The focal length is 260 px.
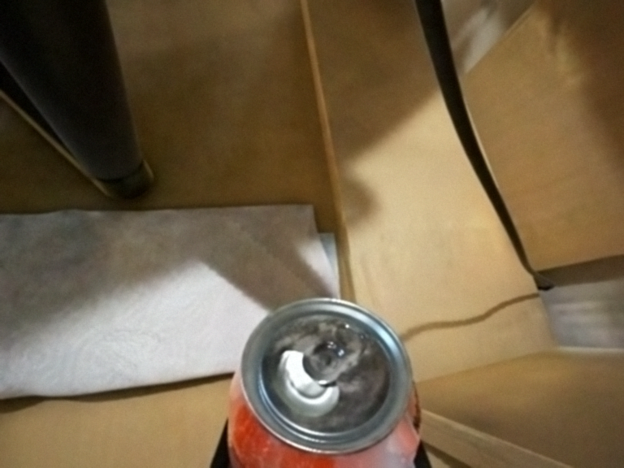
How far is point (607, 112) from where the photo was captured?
0.872ft

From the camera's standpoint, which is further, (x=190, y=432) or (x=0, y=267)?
(x=190, y=432)

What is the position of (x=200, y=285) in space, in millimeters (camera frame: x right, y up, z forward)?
(-89, -41, 211)

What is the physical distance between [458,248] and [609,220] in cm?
13.8

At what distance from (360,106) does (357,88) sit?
3.0 centimetres

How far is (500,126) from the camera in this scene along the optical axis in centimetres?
36.6

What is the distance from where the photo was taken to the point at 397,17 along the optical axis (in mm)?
439

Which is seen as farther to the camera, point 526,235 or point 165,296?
point 526,235

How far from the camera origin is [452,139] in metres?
0.38

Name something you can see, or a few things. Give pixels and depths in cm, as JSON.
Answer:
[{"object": "black cable", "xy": [427, 14], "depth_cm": 5.7}]

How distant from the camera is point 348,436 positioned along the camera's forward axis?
0.07 m

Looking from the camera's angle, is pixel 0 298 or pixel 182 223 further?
pixel 182 223

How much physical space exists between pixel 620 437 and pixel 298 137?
32.3 cm

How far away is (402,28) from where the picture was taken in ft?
1.42

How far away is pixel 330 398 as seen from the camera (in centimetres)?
8.4

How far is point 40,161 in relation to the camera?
0.738 ft

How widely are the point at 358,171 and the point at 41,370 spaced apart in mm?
301

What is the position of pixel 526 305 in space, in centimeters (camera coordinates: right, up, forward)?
(25.3, -8.4, 31.2)
